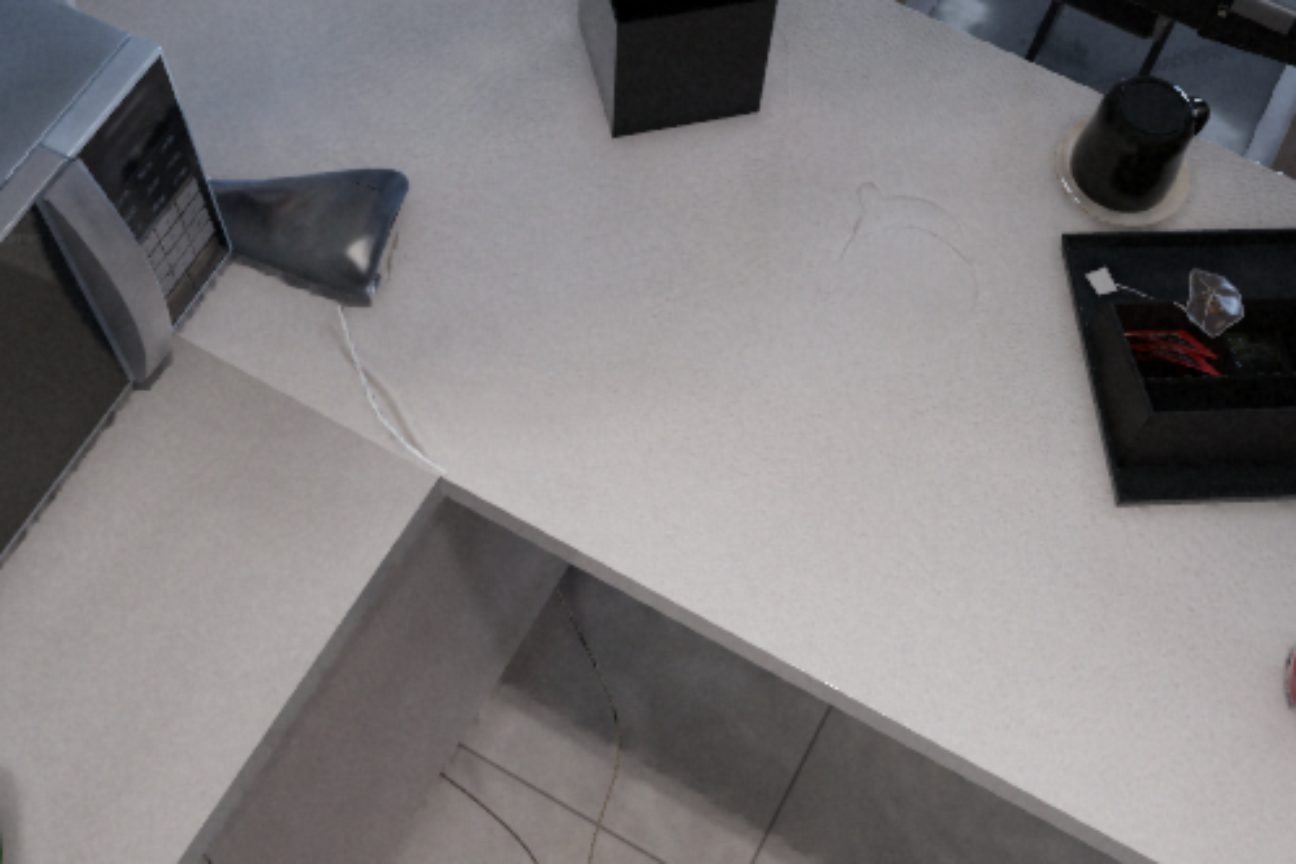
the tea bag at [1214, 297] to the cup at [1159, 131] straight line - 0.15 m.
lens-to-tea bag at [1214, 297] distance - 1.28 m.
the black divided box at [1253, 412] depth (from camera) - 1.22 m.
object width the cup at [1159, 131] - 0.08 m.
